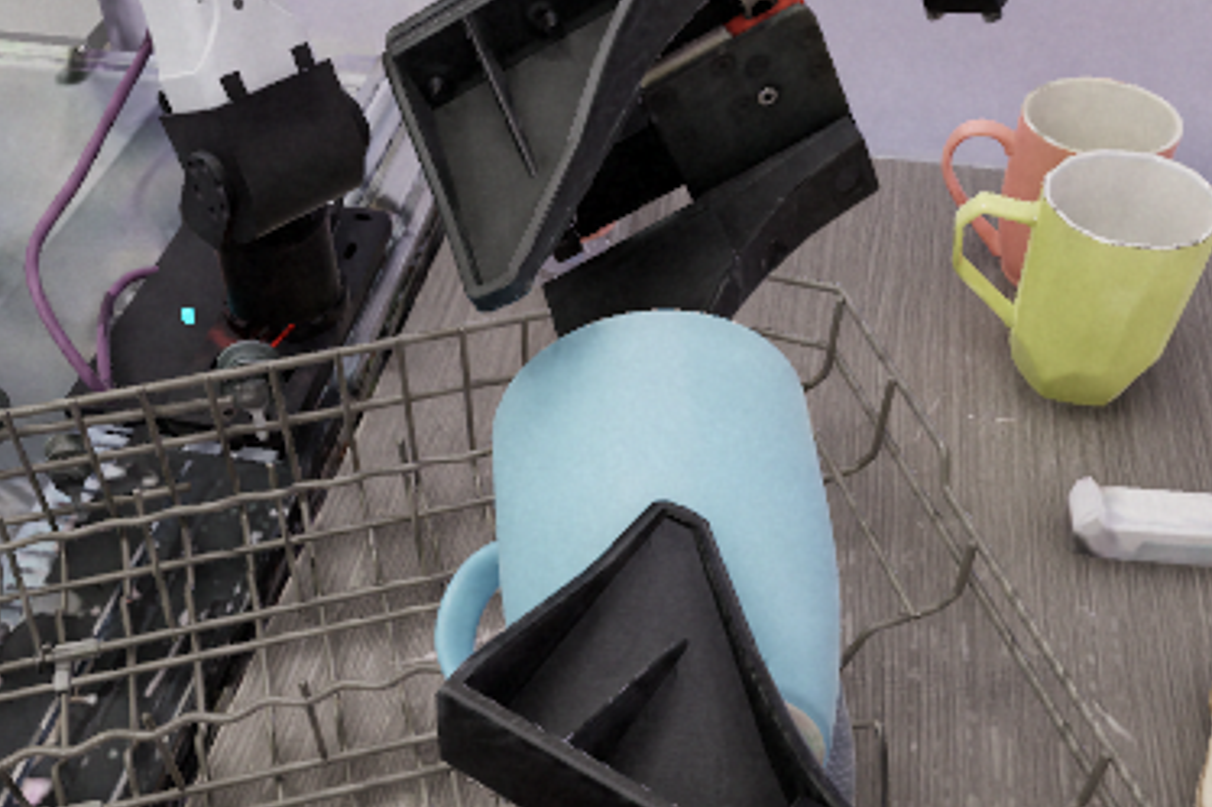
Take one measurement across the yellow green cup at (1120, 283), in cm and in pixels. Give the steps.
Actual size ≈ 10.7 cm
Edges: (1048, 172), (1163, 350)
Size in pixels = √((1163 − 1048)² + (350 − 172)²) = 212 px
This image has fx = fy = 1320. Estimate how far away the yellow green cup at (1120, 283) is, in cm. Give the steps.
Distance from the camera = focal length × actual size / size in pixels = 1320 × 10.7 / 212 = 66.6 cm
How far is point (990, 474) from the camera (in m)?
0.670
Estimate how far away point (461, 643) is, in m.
0.366
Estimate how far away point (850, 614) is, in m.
0.610
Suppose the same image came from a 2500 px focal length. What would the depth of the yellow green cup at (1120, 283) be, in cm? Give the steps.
Distance from the camera = focal length × actual size / size in pixels = 2500 × 10.7 / 212 = 126.2 cm
